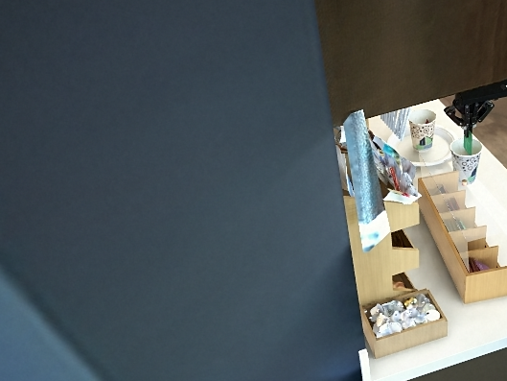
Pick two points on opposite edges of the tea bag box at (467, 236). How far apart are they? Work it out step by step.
Actual span ≈ 39.7 cm
Edge pixels: (426, 147), (496, 298)
Apparent span = √((496 − 426)² + (298 − 147)²) = 166 px
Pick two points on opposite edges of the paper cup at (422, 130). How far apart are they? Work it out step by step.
Actual span ≈ 7.2 cm
Edge pixels: (410, 128), (433, 132)
Apparent span = √((433 − 410)² + (132 − 128)²) = 23 px
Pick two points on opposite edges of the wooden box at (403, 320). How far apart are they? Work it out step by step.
Actual span ≈ 10.8 cm
Edge pixels: (396, 297), (412, 347)
Apparent span = √((412 − 396)² + (347 − 297)²) = 52 px
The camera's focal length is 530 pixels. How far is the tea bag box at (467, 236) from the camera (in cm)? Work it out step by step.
Distance from the camera = focal length × actual span / apparent span = 530 × 39.7 / 166 = 126.8 cm
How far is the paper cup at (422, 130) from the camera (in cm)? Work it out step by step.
Distance from the camera = focal length × actual span / apparent span = 530 × 7.2 / 23 = 165.9 cm
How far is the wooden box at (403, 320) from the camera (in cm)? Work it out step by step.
Distance from the camera = focal length × actual span / apparent span = 530 × 10.8 / 52 = 110.1 cm
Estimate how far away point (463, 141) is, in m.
1.498
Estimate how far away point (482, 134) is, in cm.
313.0
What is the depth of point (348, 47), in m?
0.666
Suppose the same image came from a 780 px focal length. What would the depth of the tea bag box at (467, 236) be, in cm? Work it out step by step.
Distance from the camera = focal length × actual span / apparent span = 780 × 39.7 / 166 = 186.5 cm
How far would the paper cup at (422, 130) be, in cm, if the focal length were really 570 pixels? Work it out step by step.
Distance from the camera = focal length × actual span / apparent span = 570 × 7.2 / 23 = 178.4 cm
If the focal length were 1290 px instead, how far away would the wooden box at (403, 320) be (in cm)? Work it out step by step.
Distance from the camera = focal length × actual span / apparent span = 1290 × 10.8 / 52 = 267.9 cm
